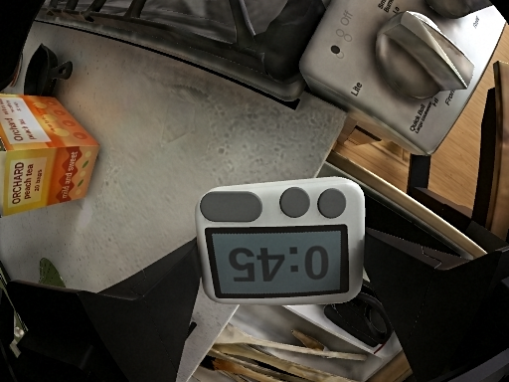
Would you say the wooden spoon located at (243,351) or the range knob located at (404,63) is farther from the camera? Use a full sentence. Measured from the camera, the farther of the wooden spoon located at (243,351) and the range knob located at (404,63) is the wooden spoon.
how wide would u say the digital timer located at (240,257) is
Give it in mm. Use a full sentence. A gripper closing on the digital timer located at (240,257) needs an opening of about 69 mm.
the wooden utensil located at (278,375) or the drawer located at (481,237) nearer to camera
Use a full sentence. The wooden utensil located at (278,375) and the drawer located at (481,237) differ in depth, and the closer of them is the drawer.
